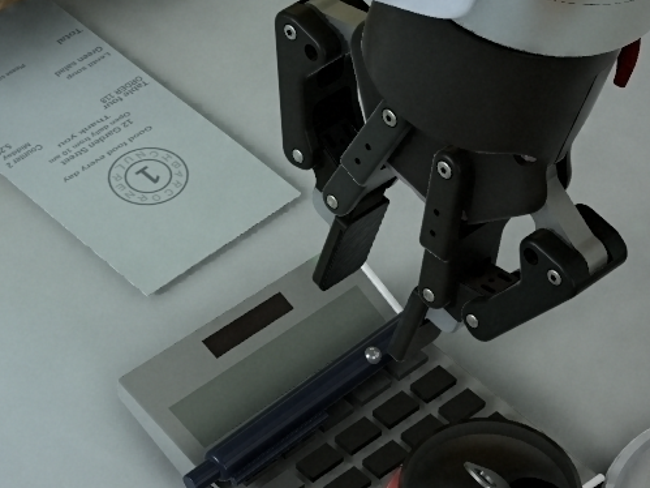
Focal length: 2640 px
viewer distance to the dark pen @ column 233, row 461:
91 centimeters
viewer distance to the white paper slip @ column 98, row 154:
104 centimeters
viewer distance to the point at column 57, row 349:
98 centimeters
